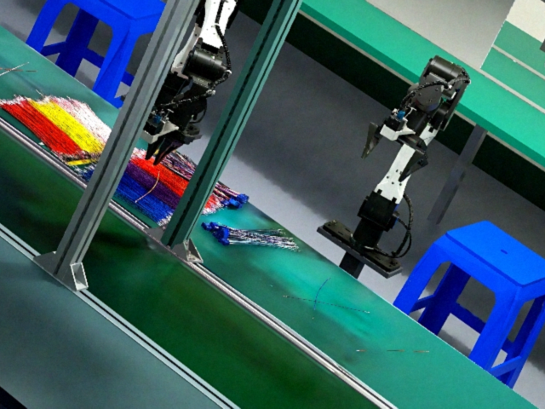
viewer distance to the surface at [100, 133] = 13.8 feet
3D distance between the surface at [391, 4] and the surface at [183, 363] = 2.6 feet
camera range to the surface at [112, 266] = 12.0 feet
the surface at [391, 4] distance from lens = 11.5 feet
measured depth of the surface at [183, 363] = 11.3 feet
